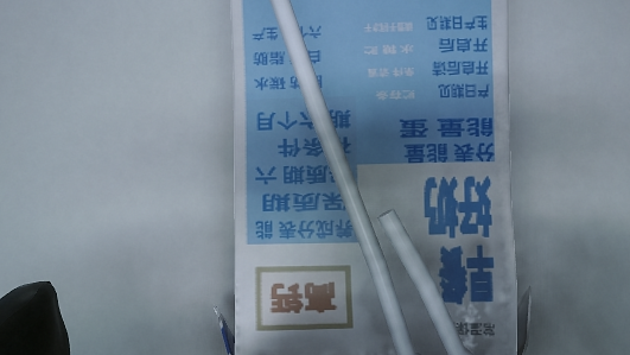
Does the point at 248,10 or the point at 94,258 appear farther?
the point at 94,258

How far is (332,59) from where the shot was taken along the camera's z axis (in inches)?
6.58

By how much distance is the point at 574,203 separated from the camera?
0.667 feet

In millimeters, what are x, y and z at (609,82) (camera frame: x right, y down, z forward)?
(81, -26, 206)

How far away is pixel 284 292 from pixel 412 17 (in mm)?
67

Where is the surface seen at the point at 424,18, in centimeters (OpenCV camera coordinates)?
(2.4, -3.5, 16.7)

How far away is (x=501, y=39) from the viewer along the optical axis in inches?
6.58

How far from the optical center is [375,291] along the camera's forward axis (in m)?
0.165

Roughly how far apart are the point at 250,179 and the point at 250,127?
12 millimetres

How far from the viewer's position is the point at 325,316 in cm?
16.7

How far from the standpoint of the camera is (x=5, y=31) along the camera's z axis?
216 mm

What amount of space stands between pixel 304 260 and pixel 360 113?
0.114 ft

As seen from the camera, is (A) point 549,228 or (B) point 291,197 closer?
(B) point 291,197

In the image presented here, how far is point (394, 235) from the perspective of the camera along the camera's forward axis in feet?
0.529

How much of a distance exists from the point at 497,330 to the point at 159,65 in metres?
0.116

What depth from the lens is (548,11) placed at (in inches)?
8.23

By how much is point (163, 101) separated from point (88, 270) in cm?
5.1

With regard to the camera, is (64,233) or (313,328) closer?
(313,328)

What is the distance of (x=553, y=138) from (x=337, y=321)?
8.3 cm

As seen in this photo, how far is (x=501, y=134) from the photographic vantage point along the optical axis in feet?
0.547

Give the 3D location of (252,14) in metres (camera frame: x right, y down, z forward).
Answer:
(-0.014, -0.036, 0.169)
